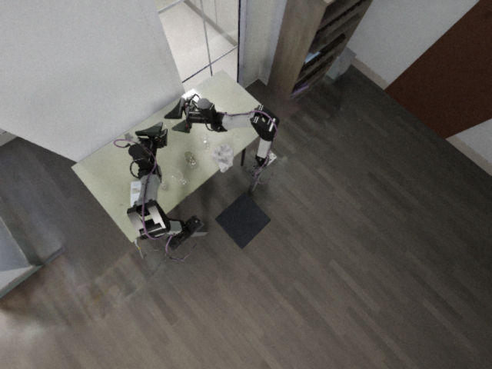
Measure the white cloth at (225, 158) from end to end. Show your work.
Actual size: about 14.5 cm
Endpoints: (217, 146), (231, 166)
Apparent size = sqrt((231 - 217)^2 + (166 - 146)^2) = 24 px
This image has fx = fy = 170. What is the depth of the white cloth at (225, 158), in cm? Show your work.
Distance from the camera = focal length * actual size / apparent size = 170 * 14.5 / 24 = 102.7 cm
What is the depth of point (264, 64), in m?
2.00
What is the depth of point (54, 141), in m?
0.88
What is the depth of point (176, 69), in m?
1.06
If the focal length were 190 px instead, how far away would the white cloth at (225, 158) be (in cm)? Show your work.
Distance from the camera = focal length * actual size / apparent size = 190 * 14.5 / 24 = 114.8 cm
